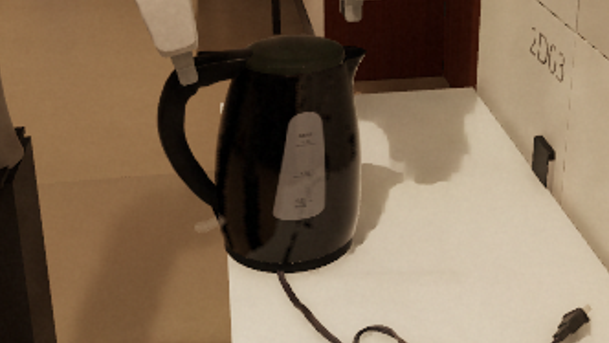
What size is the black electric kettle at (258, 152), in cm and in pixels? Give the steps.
Actual size ≈ 23.1 cm
Opposite edges: (255, 260), (263, 38)
Size in pixels = √((263 − 255)² + (260 − 38)²) = 222 px
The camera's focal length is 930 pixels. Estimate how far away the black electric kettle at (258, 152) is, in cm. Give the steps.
Distance from the camera = focal length × actual size / size in pixels = 930 × 23.1 / 222 = 96.8 cm
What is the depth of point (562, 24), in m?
1.116
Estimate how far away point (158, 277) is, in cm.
230.3
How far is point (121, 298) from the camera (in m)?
2.221
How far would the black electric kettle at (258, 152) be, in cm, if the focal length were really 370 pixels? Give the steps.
Distance from the camera = focal length × actual size / size in pixels = 370 × 23.1 / 222 = 38.5 cm
